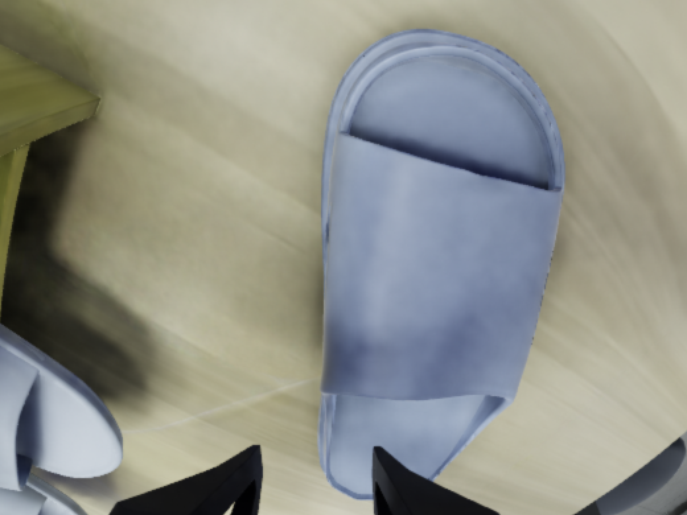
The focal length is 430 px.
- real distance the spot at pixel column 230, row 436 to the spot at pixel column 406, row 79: 237 mm
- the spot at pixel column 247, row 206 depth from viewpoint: 184 mm
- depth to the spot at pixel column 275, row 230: 190 mm
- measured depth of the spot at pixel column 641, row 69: 151 mm
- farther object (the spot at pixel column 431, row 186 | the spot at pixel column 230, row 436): the spot at pixel column 230, row 436
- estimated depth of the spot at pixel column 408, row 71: 143 mm
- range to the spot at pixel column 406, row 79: 145 mm
